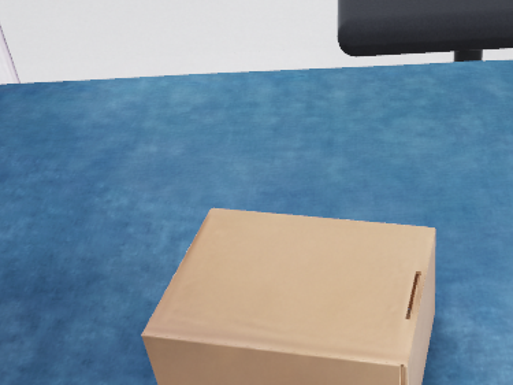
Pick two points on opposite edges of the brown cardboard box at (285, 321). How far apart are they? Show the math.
Actual size ≈ 12.1 cm
Opposite edges: (158, 304), (429, 341)
Size in the image = √((429 - 158)² + (341 - 304)²) = 274 px
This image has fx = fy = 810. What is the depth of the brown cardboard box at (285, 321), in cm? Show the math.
Distance from the camera = focal length · actual size / size in the image = 810 · 12.1 / 274 = 35.8 cm
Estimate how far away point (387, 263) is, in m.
0.369
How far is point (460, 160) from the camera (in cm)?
53.1
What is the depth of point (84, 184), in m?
0.530
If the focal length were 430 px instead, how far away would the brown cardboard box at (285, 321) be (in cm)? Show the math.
Distance from the camera = focal length · actual size / size in the image = 430 · 12.1 / 274 = 19.0 cm
